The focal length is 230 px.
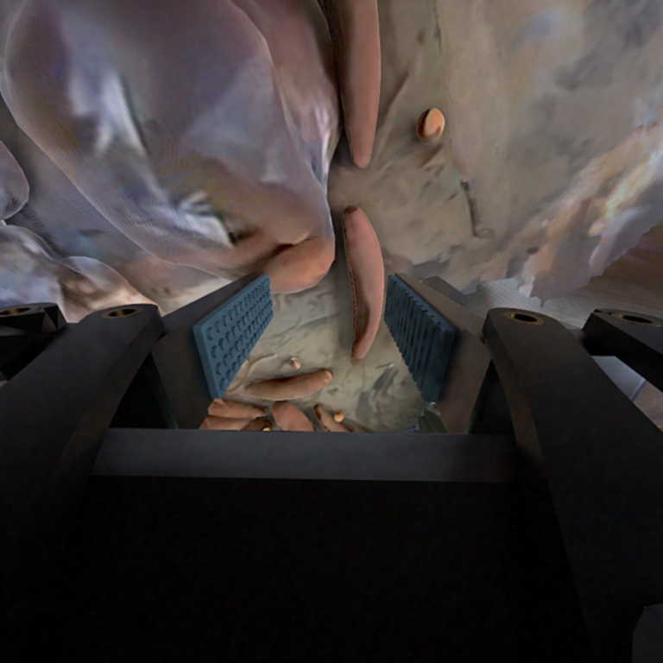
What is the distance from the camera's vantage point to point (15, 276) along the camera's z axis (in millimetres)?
168

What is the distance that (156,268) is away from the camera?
0.715ft

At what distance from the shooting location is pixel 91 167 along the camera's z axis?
0.11m

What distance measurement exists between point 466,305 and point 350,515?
0.24 meters

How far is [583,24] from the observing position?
0.12 meters

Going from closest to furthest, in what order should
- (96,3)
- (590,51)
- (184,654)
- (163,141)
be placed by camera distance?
(184,654), (96,3), (163,141), (590,51)

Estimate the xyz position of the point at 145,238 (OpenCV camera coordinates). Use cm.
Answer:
(-11.5, -5.7, 14.3)

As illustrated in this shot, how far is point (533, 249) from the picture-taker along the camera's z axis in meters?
0.19

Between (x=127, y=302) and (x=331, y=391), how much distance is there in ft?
0.76

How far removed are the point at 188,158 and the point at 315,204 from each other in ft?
0.21

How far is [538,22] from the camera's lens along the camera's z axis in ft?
0.41

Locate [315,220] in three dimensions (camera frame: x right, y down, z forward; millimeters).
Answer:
(-9, -64, 134)

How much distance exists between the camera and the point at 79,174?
12.3cm

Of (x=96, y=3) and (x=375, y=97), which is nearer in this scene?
(x=96, y=3)

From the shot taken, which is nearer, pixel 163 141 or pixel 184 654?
pixel 184 654

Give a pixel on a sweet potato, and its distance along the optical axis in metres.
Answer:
(356, 78), 0.125 metres

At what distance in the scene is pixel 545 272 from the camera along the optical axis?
203 millimetres

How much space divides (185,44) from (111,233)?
181mm
